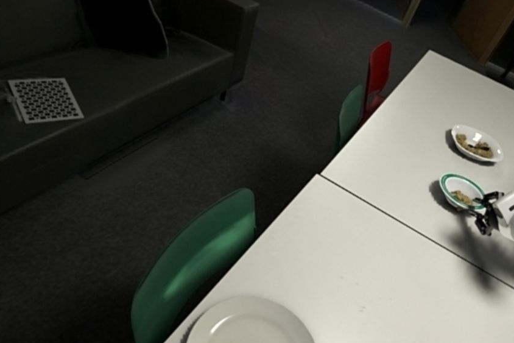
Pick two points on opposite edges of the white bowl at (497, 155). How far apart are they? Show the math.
Physical size ≈ 20.9 cm
Edges: (451, 134), (502, 154)
Size in pixels = √((502 − 451)² + (154 − 134)²) = 55 px
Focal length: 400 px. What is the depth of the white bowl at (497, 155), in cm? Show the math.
Depth = focal length × physical size / size in pixels = 400 × 20.9 / 55 = 152.0 cm
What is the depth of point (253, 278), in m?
0.911
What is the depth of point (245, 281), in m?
0.898
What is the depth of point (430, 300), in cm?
99.7
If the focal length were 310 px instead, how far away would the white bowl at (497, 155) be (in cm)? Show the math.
Depth = focal length × physical size / size in pixels = 310 × 20.9 / 55 = 117.8 cm
